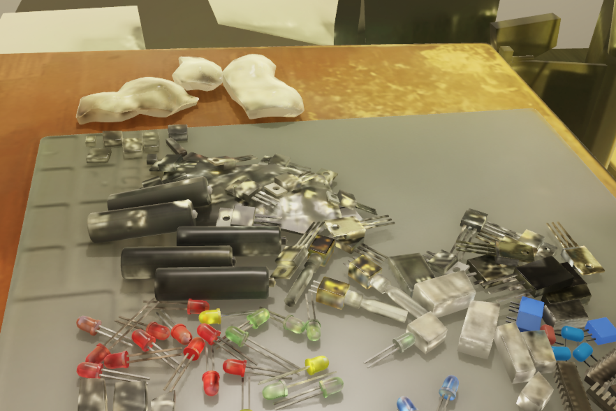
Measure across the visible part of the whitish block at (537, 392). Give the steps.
Actual size ≈ 1.4 cm
Edges: (523, 410), (547, 381)
Size in pixels = √((547 − 523)² + (410 − 381)²) = 38 px
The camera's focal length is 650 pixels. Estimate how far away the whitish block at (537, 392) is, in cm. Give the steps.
Depth = focal length × actual size / size in pixels = 650 × 1.4 / 38 = 23.9 cm
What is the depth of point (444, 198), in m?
0.347
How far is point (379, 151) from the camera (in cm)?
37.9
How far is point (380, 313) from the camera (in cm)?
27.2
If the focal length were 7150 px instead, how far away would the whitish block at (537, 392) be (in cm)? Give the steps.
Depth = focal length × actual size / size in pixels = 7150 × 1.4 / 38 = 263.4 cm
